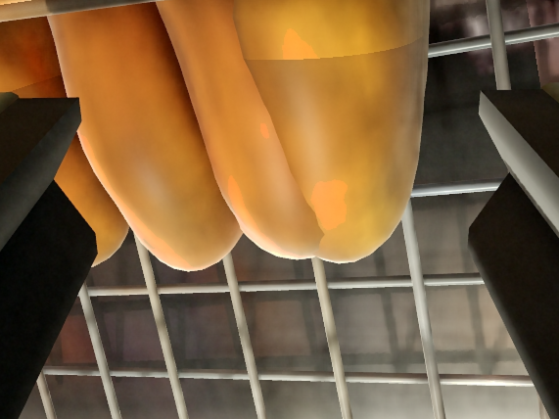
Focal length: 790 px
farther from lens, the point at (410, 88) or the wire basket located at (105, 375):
wire basket located at (105, 375)
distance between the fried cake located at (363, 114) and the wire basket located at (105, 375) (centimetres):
17.0
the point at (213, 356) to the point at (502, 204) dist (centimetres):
21.3
